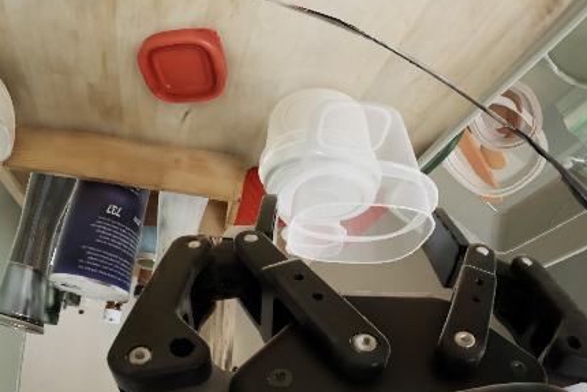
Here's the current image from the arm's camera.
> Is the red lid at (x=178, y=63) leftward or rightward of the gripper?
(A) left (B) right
(A) left
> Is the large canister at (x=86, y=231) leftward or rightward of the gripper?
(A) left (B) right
(A) left
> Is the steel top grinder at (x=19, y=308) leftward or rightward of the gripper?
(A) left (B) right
(A) left
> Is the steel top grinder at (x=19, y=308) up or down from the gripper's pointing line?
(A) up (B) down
(B) down
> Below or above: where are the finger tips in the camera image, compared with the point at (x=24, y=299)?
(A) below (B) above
(B) above
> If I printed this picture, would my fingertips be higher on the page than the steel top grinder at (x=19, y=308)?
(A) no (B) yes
(B) yes
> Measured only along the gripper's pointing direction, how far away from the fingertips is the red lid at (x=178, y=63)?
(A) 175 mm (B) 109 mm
(B) 109 mm
